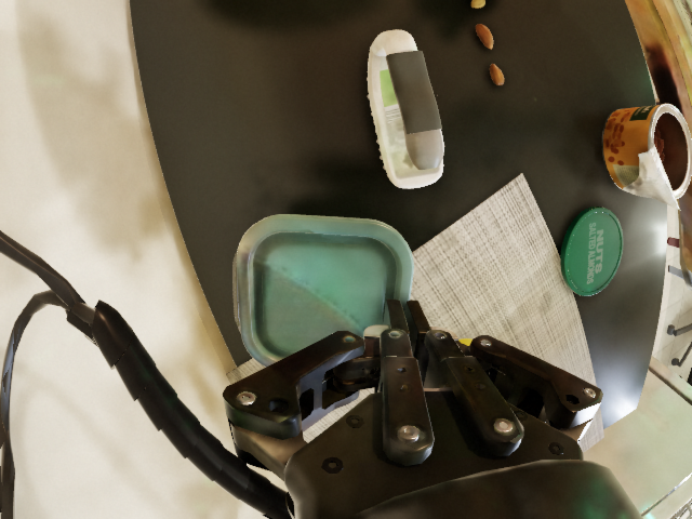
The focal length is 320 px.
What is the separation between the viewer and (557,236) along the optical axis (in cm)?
24.4

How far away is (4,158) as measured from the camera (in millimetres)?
83

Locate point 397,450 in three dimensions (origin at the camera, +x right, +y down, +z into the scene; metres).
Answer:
(0.012, 0.043, 0.064)

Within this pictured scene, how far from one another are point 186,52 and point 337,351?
247mm

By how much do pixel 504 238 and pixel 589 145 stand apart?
12.9 centimetres

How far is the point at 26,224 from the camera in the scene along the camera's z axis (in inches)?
3.82

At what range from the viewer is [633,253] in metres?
0.251

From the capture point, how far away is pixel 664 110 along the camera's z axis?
154 mm

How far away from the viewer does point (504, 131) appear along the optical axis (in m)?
0.219

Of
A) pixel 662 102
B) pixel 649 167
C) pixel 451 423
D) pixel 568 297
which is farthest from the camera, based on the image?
pixel 662 102

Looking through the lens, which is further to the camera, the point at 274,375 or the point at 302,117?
the point at 302,117

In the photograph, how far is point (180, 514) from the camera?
13.7 centimetres

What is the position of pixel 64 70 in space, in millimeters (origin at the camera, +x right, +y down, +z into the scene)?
(-175, -117, 119)

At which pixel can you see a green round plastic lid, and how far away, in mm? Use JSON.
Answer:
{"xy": [597, 253], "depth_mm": 242}

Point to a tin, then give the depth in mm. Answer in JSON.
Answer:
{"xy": [626, 152], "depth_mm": 191}

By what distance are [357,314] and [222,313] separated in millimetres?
139

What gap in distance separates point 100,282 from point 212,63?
176 mm

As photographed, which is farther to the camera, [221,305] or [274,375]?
[221,305]

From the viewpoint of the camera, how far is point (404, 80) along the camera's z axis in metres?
0.152
